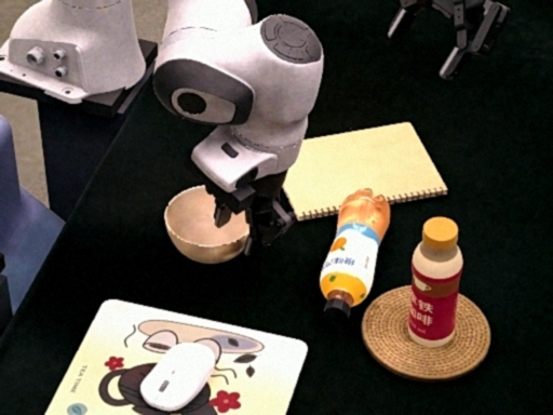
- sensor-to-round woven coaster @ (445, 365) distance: 1.6 m
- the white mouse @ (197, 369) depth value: 1.6 m
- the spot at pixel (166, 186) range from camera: 1.8 m
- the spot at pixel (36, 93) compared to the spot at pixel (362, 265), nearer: The spot at pixel (362, 265)
